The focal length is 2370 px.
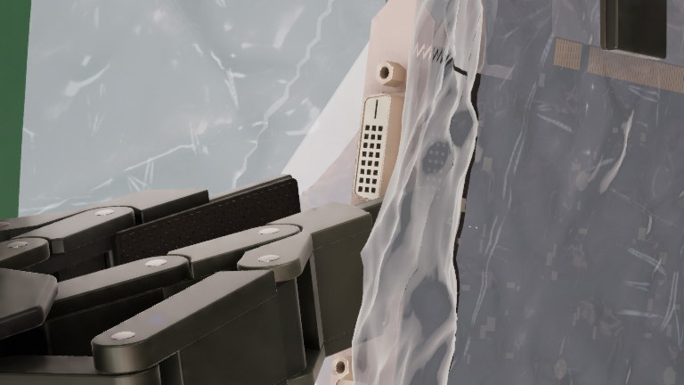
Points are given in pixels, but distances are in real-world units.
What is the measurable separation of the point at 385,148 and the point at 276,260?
3.21 inches

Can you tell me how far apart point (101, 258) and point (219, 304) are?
7.9cm

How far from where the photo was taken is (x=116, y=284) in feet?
1.404

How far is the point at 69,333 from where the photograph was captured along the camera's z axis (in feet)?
1.384

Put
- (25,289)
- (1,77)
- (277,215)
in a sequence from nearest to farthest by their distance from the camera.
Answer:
(25,289), (277,215), (1,77)

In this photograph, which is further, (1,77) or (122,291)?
(1,77)

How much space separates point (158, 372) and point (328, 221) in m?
0.076

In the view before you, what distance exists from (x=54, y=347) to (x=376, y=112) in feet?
0.382

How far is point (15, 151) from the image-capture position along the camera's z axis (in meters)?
1.978

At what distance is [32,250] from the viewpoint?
1.519 feet

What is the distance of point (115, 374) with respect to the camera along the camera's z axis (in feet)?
1.274

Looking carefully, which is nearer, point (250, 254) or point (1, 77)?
point (250, 254)

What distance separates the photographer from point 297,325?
1.425 ft

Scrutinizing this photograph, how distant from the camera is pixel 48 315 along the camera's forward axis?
1.376 ft

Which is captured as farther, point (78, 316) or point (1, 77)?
point (1, 77)

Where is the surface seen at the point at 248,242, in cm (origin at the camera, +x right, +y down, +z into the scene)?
(-1.8, 1.0, 44.8)

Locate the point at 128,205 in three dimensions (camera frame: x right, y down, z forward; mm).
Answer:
(-45, 3, 494)

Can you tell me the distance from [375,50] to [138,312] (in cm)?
11.3

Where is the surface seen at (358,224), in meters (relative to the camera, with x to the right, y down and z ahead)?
(0.003, 0.006, 0.460)

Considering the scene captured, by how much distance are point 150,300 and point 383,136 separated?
0.094 m

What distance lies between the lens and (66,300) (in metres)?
0.422

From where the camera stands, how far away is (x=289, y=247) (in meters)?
0.442

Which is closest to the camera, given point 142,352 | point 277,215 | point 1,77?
point 142,352
